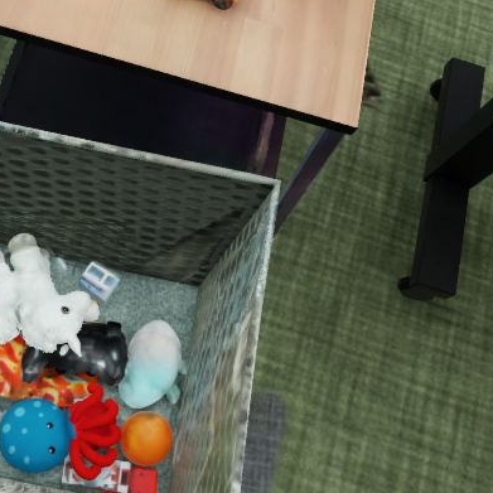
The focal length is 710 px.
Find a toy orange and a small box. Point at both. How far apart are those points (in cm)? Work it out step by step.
Toy orange: pixel (146, 433), depth ≈ 95.1 cm
Small box: pixel (98, 286), depth ≈ 104.6 cm
Offset in the image plane ≈ 19.7 cm
Depth offset = 104.6 − 95.1 = 9.5 cm
Total distance = √(offset in the image plane² + depth offset²) = √(19.7² + 9.5²) = 21.9 cm
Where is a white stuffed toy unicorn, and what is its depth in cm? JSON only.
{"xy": [27, 307], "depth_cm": 97.3}
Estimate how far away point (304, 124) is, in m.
1.258
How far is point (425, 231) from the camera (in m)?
1.087
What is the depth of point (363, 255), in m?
1.183
